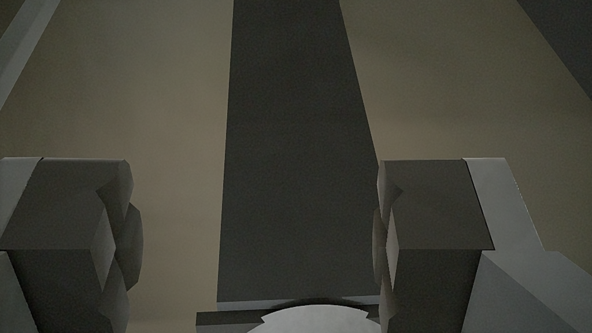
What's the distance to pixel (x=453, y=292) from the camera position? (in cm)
6.9cm.
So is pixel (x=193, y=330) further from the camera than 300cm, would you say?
No.
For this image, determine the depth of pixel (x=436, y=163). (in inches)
3.0in.
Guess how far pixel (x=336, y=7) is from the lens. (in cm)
85.6cm.
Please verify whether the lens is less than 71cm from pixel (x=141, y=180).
No.
